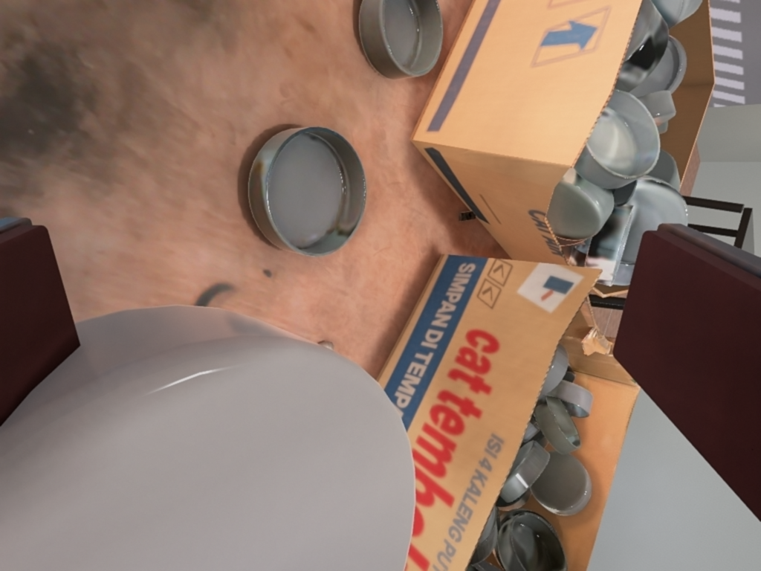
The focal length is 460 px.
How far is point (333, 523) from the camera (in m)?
0.102
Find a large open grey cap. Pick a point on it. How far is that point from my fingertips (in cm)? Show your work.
Where the fingertips would meet: at (352, 294), depth ≈ 7.6 cm
Large open grey cap: at (307, 215), depth ≈ 45.7 cm
Ahead = object depth - fingertip depth = 45.7 - 7.6 = 38.1 cm
Right of the fingertips ≈ -6.7 cm
Down from the fingertips ≈ -7.1 cm
Total distance = sqrt(ahead^2 + right^2 + down^2) = sqrt(38.1^2 + (-6.7)^2 + (-7.1)^2) = 39.3 cm
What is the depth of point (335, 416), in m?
0.097
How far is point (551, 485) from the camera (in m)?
0.731
